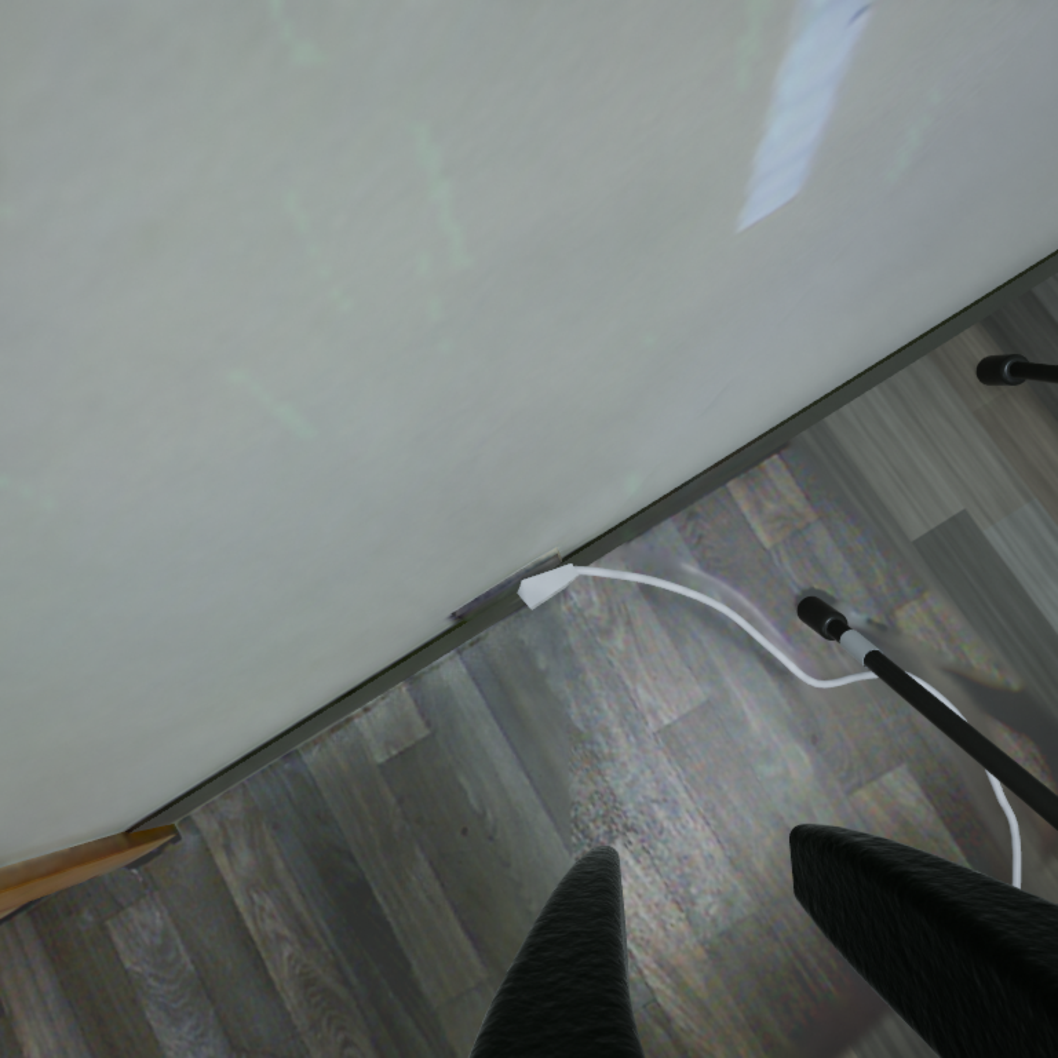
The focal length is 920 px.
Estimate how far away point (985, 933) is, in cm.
10.2
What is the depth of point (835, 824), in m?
0.925
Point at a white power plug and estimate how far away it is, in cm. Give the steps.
Location: (551, 579)
Edges: (522, 598), (573, 564)
Size in the image = √((573 - 522)² + (598 - 564)²) = 61 px
Actual size ≈ 5.6 cm
Depth = focal length · actual size / size in the image = 920 · 5.6 / 61 = 84.5 cm
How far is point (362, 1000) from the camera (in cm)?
93.8
